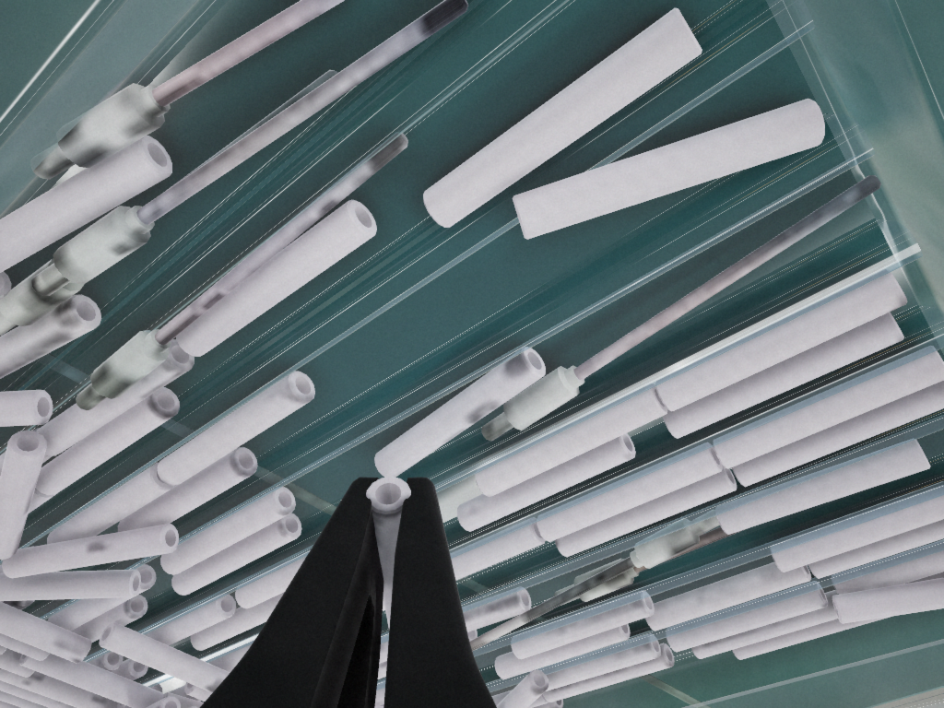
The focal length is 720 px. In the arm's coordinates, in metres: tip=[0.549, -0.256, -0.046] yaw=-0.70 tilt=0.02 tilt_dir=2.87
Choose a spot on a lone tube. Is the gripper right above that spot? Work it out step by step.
Lone tube: pixel (549, 206)
Going straight down, the gripper lands at: (410, 386)
Error right in the picture ≈ 0.019 m
Error up in the picture ≈ 0.038 m
Picture right, in the arm's axes = (cos(yaw), sin(yaw)) = (cos(-0.70), sin(-0.70)) = (0.765, -0.644)
Picture up, in the arm's axes = (-sin(yaw), cos(yaw)) = (0.644, 0.765)
Move = error right × picture right + error up × picture up = 0.019 × (0.765, -0.644) + 0.038 × (0.644, 0.765) = (0.039, 0.017) m
New position = tip + move = (0.549, -0.256) + (0.039, 0.017) = (0.588, -0.239) m
Length of the move = √(0.039² + 0.017²) = 0.043 m
Lined up (within 0.02 m)? 0.043 ≥ 0.02, so no
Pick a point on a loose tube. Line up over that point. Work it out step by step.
Loose tube: pixel (523, 697)
Going straight down, the gripper lands at: (410, 386)
Error right in the picture ≈ 0.024 m
Error up in the picture ≈ -0.109 m
Picture right, in the arm's axes = (cos(yaw), sin(yaw)) = (cos(-0.70), sin(-0.70)) = (0.765, -0.644)
Picture up, in the arm's axes = (-sin(yaw), cos(yaw)) = (0.644, 0.765)
Move = error right × picture right + error up × picture up = 0.024 × (0.765, -0.644) + (-0.109) × (0.644, 0.765) = (-0.052, -0.099) m
New position = tip + move = (0.549, -0.256) + (-0.052, -0.099) = (0.497, -0.355) m
Length of the move = √((-0.052)² + (-0.099)²) = 0.112 m
Already lined up (within 0.02 m)? 0.112 ≥ 0.02, so no
